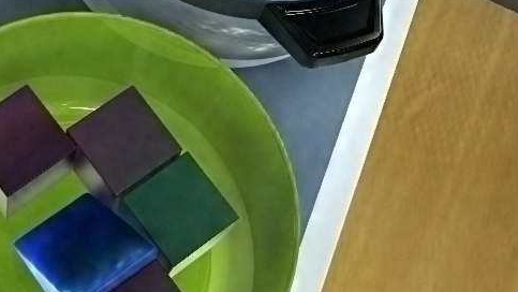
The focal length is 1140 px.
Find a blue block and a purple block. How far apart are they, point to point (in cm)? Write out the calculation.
Blue block: at (99, 237), depth ≈ 33.2 cm
Purple block: at (4, 134), depth ≈ 33.4 cm
Difference in the image plane ≈ 4.1 cm
Depth difference = 33.4 - 33.2 = 0.2 cm
Straight-line distance = √(difference in the image plane² + depth difference²) = √(4.1² + 0.2²) = 4.1 cm
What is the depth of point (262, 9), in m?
0.336
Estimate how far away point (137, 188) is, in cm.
33.3
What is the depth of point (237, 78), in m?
0.331
